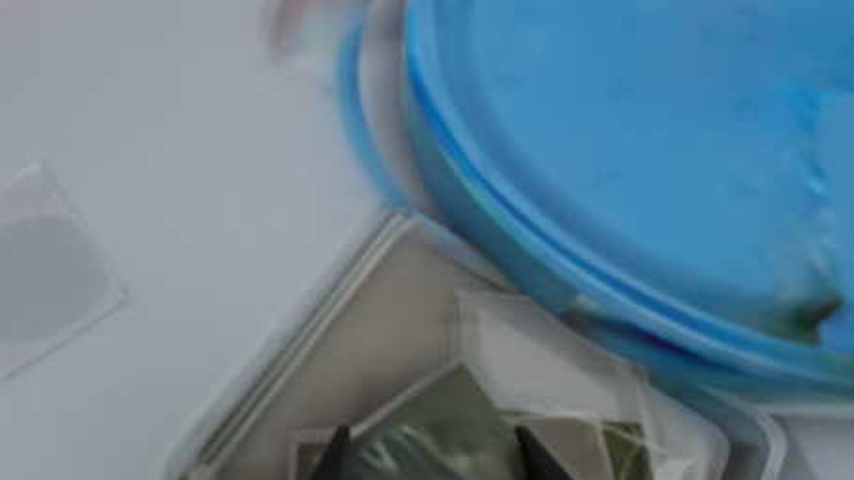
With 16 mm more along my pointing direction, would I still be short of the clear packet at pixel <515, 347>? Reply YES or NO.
YES.

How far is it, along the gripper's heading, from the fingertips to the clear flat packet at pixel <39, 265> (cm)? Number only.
8.4

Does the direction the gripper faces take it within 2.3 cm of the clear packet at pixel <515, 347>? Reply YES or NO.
NO.

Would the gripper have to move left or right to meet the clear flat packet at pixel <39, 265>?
left

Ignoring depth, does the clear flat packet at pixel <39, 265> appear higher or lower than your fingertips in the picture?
Higher.

